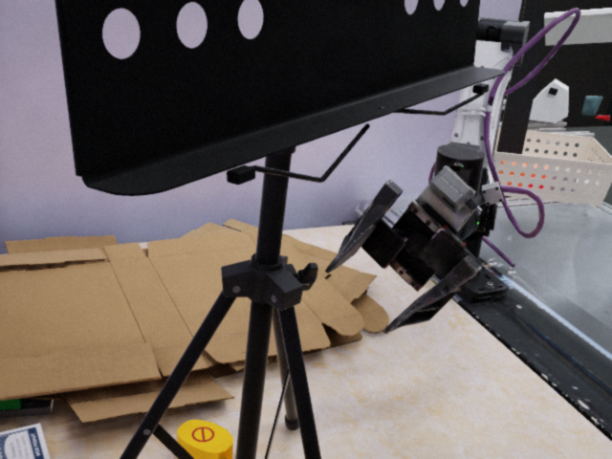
* **Euclidean the black music stand seen at (x=196, y=93)–the spot at (x=348, y=313):** 693 mm.
* **the black music stand seen at (x=196, y=93) depth from viewpoint:** 357 mm.
* **distance camera to the spot at (x=328, y=200):** 1427 mm.
* **the spot at (x=78, y=11) distance from lens:** 293 mm.
